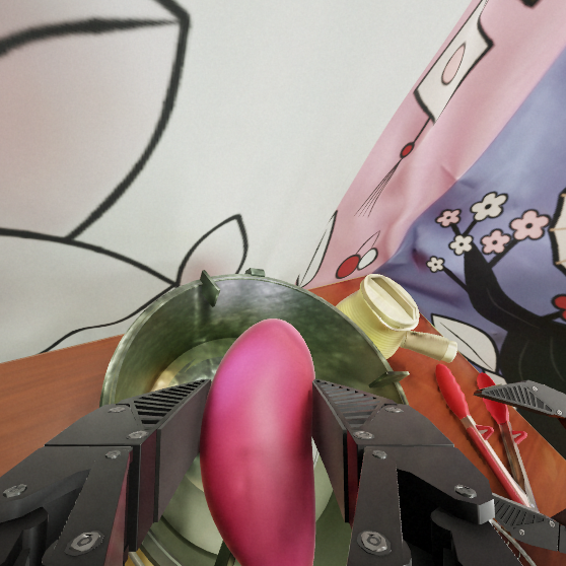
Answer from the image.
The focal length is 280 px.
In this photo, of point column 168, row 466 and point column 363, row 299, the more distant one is point column 363, row 299.
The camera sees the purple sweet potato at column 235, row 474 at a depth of 9.6 cm.
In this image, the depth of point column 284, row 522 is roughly 9.3 cm.
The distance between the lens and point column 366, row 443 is 6.8 cm.
